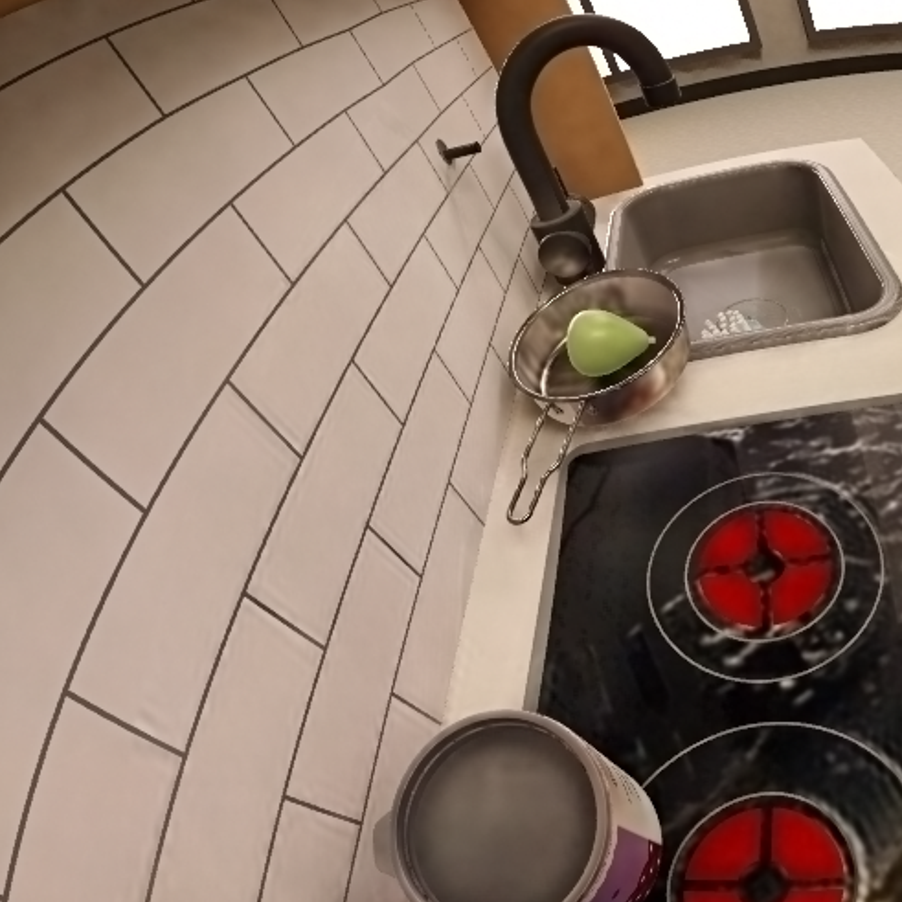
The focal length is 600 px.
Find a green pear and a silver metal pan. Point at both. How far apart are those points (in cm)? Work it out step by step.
Green pear: pixel (605, 338), depth ≈ 28.1 cm
Silver metal pan: pixel (653, 309), depth ≈ 31.6 cm
Difference across the image ≈ 4.4 cm
Depth difference = 31.6 - 28.1 = 3.5 cm
Straight-line distance = sqrt(difference across the image^2 + depth difference^2) = sqrt(4.4^2 + 3.5^2) = 5.6 cm
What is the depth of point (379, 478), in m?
0.22
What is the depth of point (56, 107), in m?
0.09
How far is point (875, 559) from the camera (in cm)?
19.4
